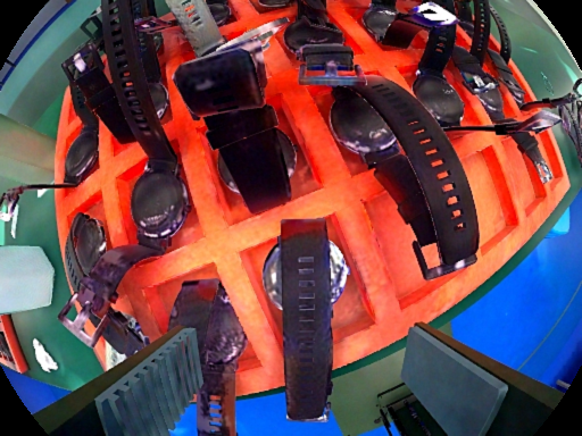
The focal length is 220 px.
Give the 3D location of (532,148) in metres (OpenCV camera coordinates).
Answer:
(0.187, -0.054, 0.094)

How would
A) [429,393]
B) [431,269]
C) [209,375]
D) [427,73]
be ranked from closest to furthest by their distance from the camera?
[429,393] < [431,269] < [209,375] < [427,73]

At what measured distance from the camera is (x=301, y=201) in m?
0.113

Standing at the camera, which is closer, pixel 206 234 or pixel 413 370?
pixel 413 370

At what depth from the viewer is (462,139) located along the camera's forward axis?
0.115 m

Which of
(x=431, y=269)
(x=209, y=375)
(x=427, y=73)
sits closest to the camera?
(x=431, y=269)

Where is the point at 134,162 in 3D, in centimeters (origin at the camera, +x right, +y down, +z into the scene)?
(-10.2, -3.6, 11.9)

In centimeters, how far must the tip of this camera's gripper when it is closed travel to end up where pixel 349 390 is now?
77.7

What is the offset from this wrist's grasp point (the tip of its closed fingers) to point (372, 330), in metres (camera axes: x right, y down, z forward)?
(0.040, 0.012, 0.041)

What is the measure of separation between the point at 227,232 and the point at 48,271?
222 millimetres

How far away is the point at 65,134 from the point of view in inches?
4.93

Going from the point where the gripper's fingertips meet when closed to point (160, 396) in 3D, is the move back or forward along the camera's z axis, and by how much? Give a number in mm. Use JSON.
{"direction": "back", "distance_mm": 28}

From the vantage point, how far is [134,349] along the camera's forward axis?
7.9 cm

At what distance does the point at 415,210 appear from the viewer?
0.090m

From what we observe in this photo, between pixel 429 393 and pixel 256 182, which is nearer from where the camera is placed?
pixel 429 393

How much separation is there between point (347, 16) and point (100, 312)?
253mm

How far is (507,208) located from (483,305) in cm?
123.7

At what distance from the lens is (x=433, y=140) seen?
71 mm

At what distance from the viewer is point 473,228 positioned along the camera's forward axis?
2.57 inches

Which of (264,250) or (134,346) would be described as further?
(264,250)

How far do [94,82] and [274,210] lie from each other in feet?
0.430

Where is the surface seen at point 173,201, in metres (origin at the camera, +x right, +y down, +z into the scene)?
(-0.066, -0.009, 0.114)

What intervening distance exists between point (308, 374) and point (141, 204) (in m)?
0.132

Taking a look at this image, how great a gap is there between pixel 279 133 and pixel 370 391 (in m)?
0.851

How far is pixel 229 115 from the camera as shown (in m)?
0.066

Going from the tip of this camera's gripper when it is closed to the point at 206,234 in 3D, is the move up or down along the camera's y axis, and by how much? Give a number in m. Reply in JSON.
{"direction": "up", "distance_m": 0.041}

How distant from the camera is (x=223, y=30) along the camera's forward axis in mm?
128
